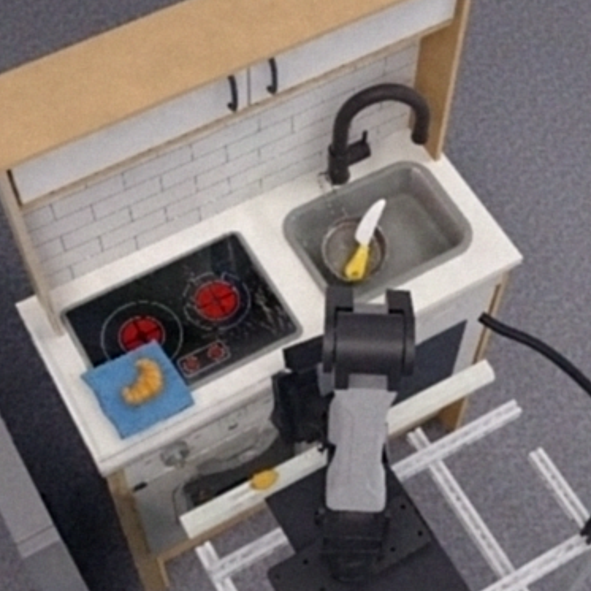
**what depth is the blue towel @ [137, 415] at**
approximately 1.54 metres

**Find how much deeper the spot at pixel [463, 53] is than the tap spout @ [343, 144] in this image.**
approximately 1.04 metres

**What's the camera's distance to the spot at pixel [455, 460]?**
approximately 2.21 metres

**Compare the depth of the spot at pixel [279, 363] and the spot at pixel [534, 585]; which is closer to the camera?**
the spot at pixel [279, 363]

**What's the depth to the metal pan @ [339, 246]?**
approximately 1.74 metres

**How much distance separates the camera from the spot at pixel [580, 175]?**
approximately 2.54 metres

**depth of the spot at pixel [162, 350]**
approximately 1.58 metres

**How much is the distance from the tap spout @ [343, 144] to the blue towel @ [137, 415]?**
approximately 0.47 metres

